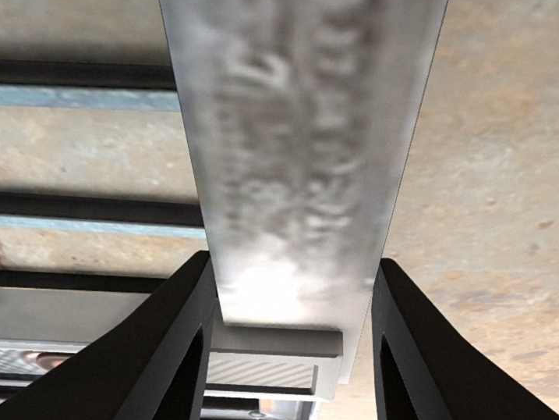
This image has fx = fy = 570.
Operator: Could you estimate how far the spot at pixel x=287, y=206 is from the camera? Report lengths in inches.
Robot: Approx. 3.8 in.
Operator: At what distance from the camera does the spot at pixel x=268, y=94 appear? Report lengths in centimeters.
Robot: Approx. 7.5 cm.
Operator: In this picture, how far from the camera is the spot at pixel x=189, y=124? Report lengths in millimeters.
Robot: Approx. 81 mm.
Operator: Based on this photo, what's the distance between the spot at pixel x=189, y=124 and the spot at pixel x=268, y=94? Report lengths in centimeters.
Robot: Approx. 1.3 cm.
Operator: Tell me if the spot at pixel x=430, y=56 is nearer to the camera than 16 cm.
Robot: Yes.
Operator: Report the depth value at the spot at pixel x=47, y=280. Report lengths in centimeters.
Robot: Approx. 30.4 cm.
